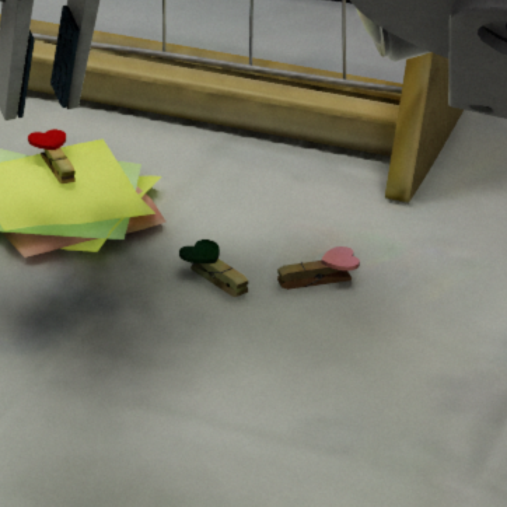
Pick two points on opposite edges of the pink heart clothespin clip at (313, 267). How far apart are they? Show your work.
Physical size ≈ 3.9 cm
Edges: (278, 273), (359, 261)
Size in the image = √((359 - 278)² + (273 - 261)²) = 82 px
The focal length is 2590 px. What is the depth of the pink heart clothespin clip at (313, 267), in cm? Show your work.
Depth = focal length · physical size / size in the image = 2590 · 3.9 / 82 = 123.2 cm
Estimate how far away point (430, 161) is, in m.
1.330
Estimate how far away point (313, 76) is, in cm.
136.5
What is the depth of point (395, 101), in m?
1.355
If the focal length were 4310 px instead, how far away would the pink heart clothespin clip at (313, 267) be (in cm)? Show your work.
Depth = focal length · physical size / size in the image = 4310 · 3.9 / 82 = 205.0 cm
